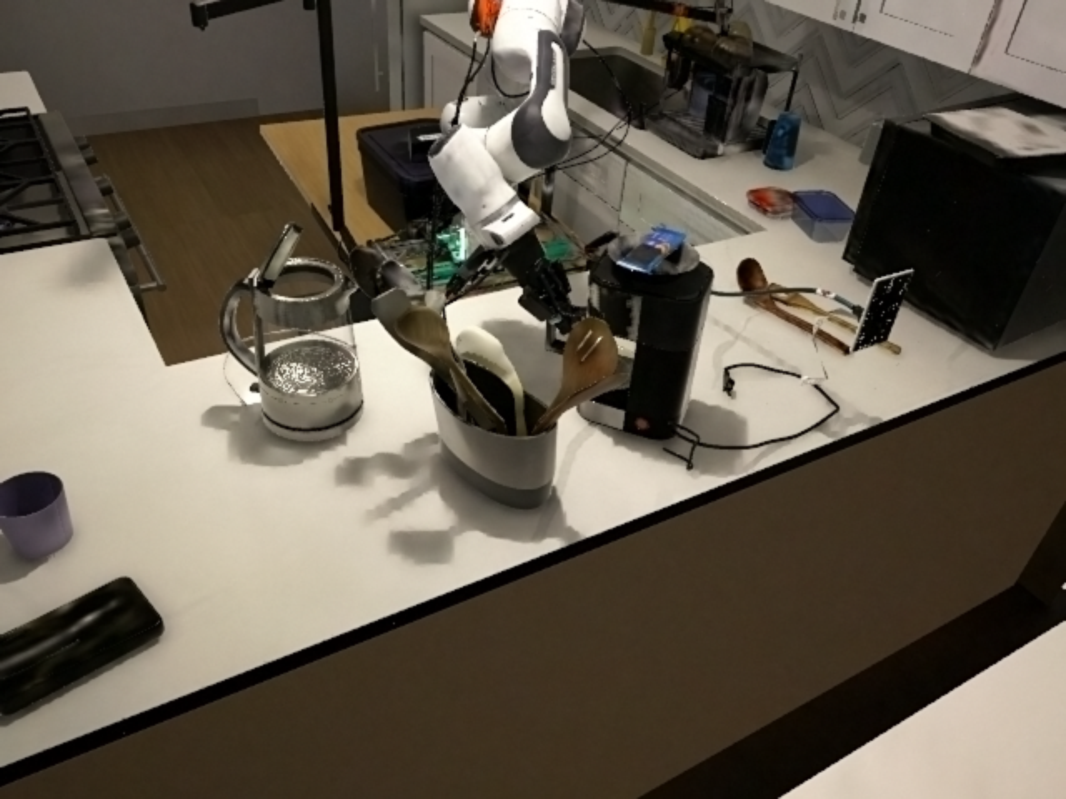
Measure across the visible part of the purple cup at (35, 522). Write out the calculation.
Physical size ≈ 11.0 cm
Edges: (24, 473), (43, 557)
Size in pixels = sqrt((43 - 24)^2 + (557 - 473)^2) = 86 px
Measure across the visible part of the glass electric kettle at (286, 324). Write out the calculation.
Physical size ≈ 25.5 cm
Edges: (241, 278), (362, 403)
Size in pixels = sqrt((362 - 241)^2 + (403 - 278)^2) = 174 px
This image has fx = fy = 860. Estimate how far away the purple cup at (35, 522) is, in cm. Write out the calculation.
Distance from the camera = focal length * physical size / size in pixels = 860 * 11.0 / 86 = 110.0 cm
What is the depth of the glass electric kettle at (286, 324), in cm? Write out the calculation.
Distance from the camera = focal length * physical size / size in pixels = 860 * 25.5 / 174 = 126.0 cm
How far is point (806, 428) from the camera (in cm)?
140.2
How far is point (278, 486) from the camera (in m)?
1.217
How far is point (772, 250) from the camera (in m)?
1.918
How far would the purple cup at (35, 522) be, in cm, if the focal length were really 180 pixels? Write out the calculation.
Distance from the camera = focal length * physical size / size in pixels = 180 * 11.0 / 86 = 23.0 cm
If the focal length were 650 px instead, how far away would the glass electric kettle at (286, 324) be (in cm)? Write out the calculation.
Distance from the camera = focal length * physical size / size in pixels = 650 * 25.5 / 174 = 95.3 cm
